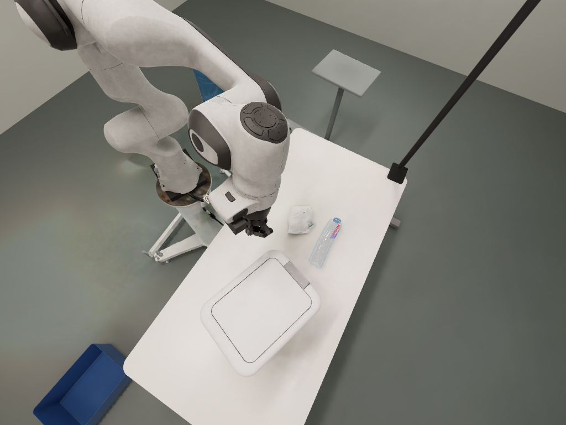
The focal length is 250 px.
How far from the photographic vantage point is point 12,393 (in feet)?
4.50

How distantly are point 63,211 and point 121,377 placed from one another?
1.23m

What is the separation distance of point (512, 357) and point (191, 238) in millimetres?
2142

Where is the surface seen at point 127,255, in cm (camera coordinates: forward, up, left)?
(170.5, -29.4, 105.2)

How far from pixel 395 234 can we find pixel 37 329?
7.813 ft

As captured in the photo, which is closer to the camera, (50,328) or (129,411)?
(129,411)

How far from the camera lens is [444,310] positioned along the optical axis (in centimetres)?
164.1

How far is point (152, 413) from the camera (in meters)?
1.36

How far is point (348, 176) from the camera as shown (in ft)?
3.77

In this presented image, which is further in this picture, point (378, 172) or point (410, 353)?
point (410, 353)

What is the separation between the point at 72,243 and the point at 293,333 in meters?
1.87

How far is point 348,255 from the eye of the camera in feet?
3.27

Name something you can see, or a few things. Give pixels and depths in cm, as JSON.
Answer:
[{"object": "clear plastic bottle", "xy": [317, 263], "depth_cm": 92.4}, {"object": "stand", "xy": [332, 71], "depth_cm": 149.2}, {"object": "white trash can", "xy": [249, 311], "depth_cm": 58.4}, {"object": "crumpled white wrapper", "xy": [301, 219], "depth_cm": 101.8}]

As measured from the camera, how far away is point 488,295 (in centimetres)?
169.3

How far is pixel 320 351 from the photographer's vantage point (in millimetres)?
851

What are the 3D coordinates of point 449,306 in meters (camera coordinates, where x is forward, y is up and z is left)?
(1.653, -0.617, -1.097)

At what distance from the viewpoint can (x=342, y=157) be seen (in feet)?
3.91

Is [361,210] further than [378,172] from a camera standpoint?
No
